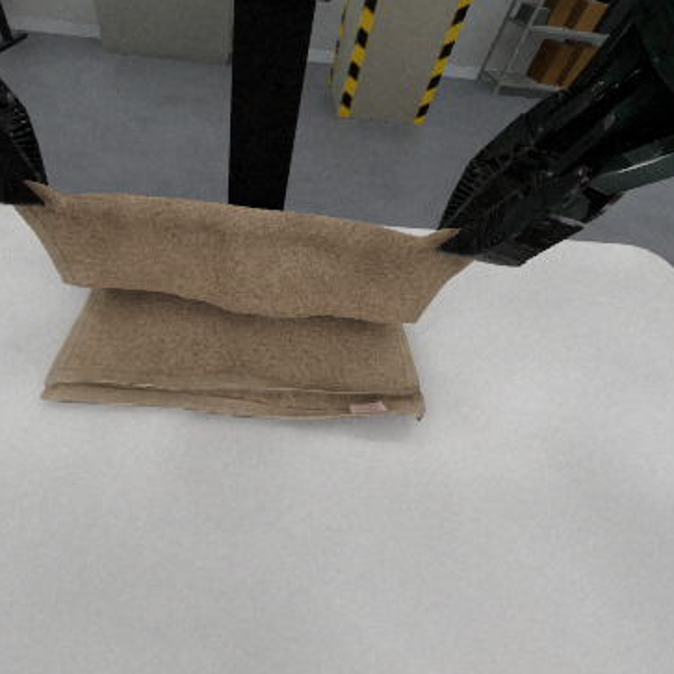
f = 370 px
Which sits further from the lens, the brown towel at column 331, row 329 or the surface at column 26, row 160?
Answer: The brown towel at column 331, row 329
I need the actual distance from the surface at column 647, row 353 to the brown towel at column 331, row 329, not the on-screen one. (Unit: centimetres) No need to be exact.
Answer: 36 centimeters
Guess how far the surface at column 647, row 353 is from the lens. (Unit: centimetres) No need to be exact.
Answer: 50 centimeters
Distance of the surface at column 25, row 440 from the lens, in centimetres? No need to be exact.
Answer: 22 centimeters
Quick one: the surface at column 411, row 396 nearer the lens than the surface at column 233, row 502? Answer yes or no.
Answer: No
How far does the camera sit from the surface at column 615, row 598, in centimetres? No need to be exact.
Answer: 30 centimeters
Compute the depth of the surface at column 168, row 450 in camera coordinates. (Unit: centimetres) No need to be exact.
Answer: 26 centimeters
